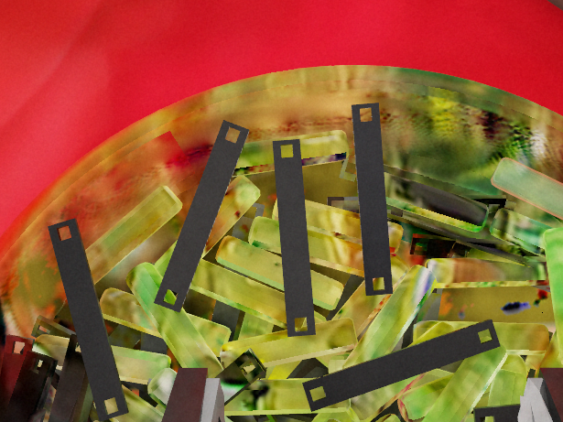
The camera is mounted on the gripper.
What depth would a depth sensor at the camera report for the small green level vial at (557,195)?
A. 107mm
B. 210mm
B. 210mm

Depth estimate for the retaining strip at (373,214), please.
A. 319mm
B. 213mm
C. 94mm
D. 142mm
B. 213mm

Which is closer: the surface at (424,417), the surface at (414,30)?
A. the surface at (414,30)
B. the surface at (424,417)
B. the surface at (424,417)

The surface at (412,393) is how far from the camera?
A. 332mm
B. 136mm
C. 212mm
C. 212mm

Tell me the distance from the camera to the surface at (308,305).
A. 207mm
B. 1036mm
C. 605mm
D. 354mm
A. 207mm

is the camera less than 200mm away from the surface at (507,37)
A. Yes
B. No
B. No

is the surface at (332,90) further away than 300mm from cam
A. No
B. Yes
A. No

need distance the small green level vial at (557,195) to the retaining strip at (373,214)
A. 51mm
B. 85mm
A. 51mm

